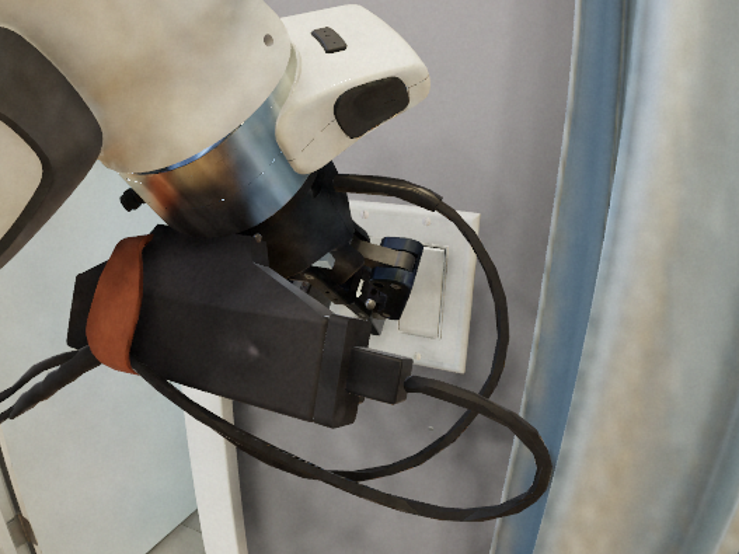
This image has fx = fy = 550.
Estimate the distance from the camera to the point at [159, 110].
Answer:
around 162 mm
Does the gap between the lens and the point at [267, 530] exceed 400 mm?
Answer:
yes
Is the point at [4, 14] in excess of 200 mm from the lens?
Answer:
no
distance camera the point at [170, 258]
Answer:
around 220 mm
